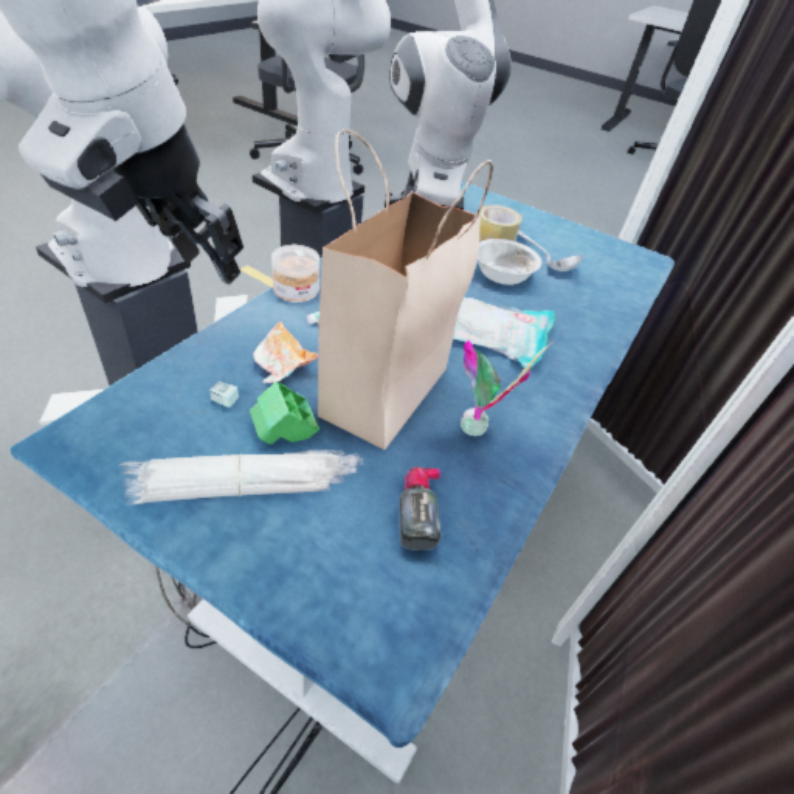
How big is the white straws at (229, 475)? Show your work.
Physical span ~ 27.6 cm
Edge pixels: (124, 483), (357, 466)
Span in pixels = sqrt((357 - 124)**2 + (483 - 466)**2) = 234 px
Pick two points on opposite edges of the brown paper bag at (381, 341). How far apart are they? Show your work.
Physical span ~ 33.1 cm
Edge pixels: (365, 440), (407, 195)
Span in pixels = sqrt((407 - 365)**2 + (440 - 195)**2) = 249 px
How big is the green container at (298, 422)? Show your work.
Physical span ~ 7.9 cm
Edge pixels: (269, 387), (293, 441)
Span in pixels = sqrt((293 - 269)**2 + (441 - 387)**2) = 59 px
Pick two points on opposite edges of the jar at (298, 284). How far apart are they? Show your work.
Physical span ~ 7.9 cm
Edge pixels: (273, 284), (319, 285)
Span in pixels = sqrt((319 - 273)**2 + (285 - 284)**2) = 46 px
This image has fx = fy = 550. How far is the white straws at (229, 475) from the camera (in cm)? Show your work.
Distance from the camera = focal length * physical span / span in pixels = 550 * 27.6 / 234 = 64.9 cm
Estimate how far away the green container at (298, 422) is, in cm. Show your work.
Distance from the camera = focal length * physical span / span in pixels = 550 * 7.9 / 59 = 73.6 cm
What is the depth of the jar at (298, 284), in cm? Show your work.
Distance from the camera = focal length * physical span / span in pixels = 550 * 7.9 / 46 = 94.5 cm
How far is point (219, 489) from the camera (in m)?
0.645
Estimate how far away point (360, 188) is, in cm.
130.3
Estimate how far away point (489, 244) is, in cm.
112.9
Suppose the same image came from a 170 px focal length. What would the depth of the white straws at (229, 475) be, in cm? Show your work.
Distance from the camera = focal length * physical span / span in pixels = 170 * 27.6 / 234 = 20.1 cm
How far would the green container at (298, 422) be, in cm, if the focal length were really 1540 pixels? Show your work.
Distance from the camera = focal length * physical span / span in pixels = 1540 * 7.9 / 59 = 206.2 cm
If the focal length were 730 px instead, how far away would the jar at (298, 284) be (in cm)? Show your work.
Distance from the camera = focal length * physical span / span in pixels = 730 * 7.9 / 46 = 125.4 cm
